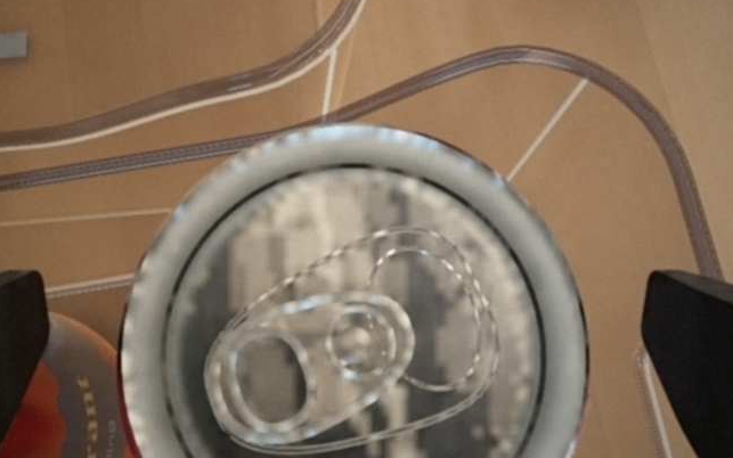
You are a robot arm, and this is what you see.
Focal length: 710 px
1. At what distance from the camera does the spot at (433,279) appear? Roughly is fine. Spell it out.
nine centimetres
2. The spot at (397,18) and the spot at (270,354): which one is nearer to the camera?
the spot at (270,354)
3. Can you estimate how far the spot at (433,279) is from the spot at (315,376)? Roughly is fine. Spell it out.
two centimetres
